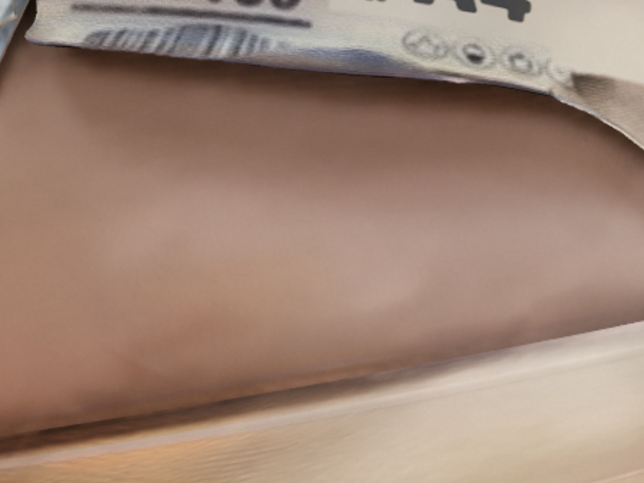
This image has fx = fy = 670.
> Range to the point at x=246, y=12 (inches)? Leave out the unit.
6.0
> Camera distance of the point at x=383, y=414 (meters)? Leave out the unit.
0.147
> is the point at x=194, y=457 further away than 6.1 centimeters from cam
yes
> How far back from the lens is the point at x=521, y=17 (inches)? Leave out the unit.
6.1
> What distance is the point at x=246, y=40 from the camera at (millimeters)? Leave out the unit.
149
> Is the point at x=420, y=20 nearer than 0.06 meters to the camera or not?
no
